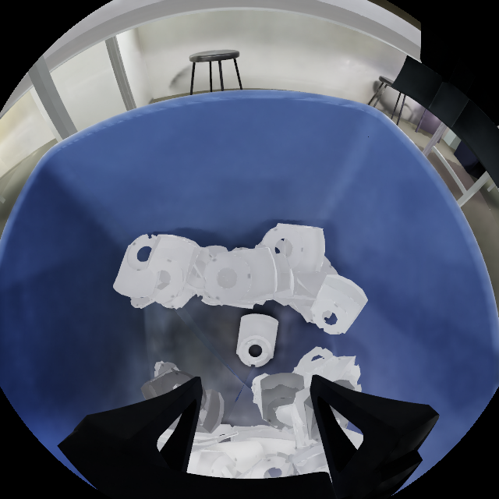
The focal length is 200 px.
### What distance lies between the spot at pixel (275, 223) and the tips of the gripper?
24.9 centimeters.

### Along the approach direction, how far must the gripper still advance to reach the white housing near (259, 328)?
18.9 centimeters.

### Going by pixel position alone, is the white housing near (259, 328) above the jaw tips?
Yes.

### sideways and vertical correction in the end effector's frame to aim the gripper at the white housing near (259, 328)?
Right by 1.1 centimeters and down by 4.8 centimeters.

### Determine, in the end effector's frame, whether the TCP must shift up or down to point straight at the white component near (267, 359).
Down.

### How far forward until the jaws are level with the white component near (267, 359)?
16.9 centimeters.

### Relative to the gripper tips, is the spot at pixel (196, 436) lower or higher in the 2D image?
Lower.

